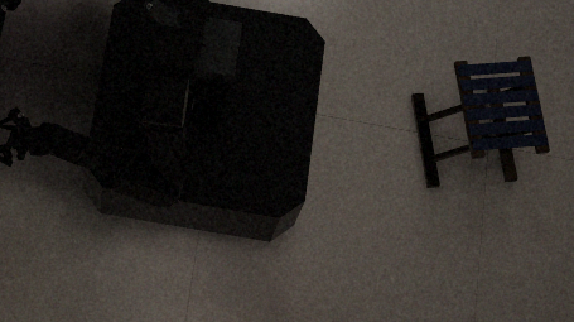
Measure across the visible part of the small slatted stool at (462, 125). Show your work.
Real span ≈ 38.1 cm
Endpoints: (417, 133), (542, 111)
Span in pixels = √((542 − 417)² + (133 − 111)²) = 127 px
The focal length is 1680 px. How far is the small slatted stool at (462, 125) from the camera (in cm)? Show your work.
Distance = focal length × real span / span in pixels = 1680 × 38.1 / 127 = 504.0 cm
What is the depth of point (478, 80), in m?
4.736
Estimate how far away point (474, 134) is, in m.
4.669
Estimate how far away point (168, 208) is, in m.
4.588
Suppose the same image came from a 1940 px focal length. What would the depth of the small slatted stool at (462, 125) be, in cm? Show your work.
Distance = focal length × real span / span in pixels = 1940 × 38.1 / 127 = 582.0 cm
